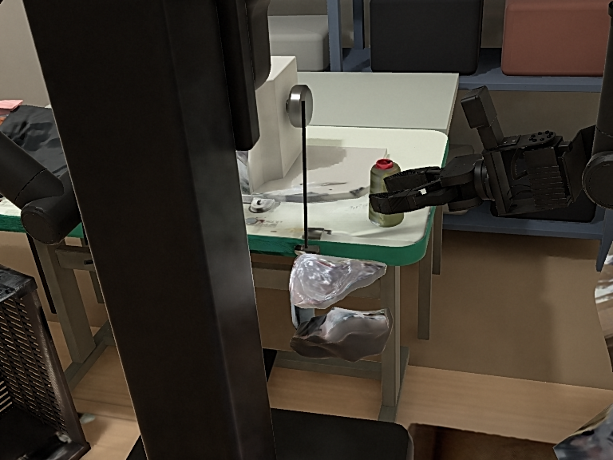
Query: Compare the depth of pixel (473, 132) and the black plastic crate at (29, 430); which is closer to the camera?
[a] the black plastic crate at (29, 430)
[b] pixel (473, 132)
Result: a
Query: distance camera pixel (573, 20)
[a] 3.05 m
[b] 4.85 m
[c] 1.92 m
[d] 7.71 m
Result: c
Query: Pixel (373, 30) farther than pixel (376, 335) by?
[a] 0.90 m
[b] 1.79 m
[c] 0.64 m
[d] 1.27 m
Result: a
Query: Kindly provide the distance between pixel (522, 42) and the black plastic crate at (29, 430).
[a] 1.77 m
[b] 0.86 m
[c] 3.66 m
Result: a
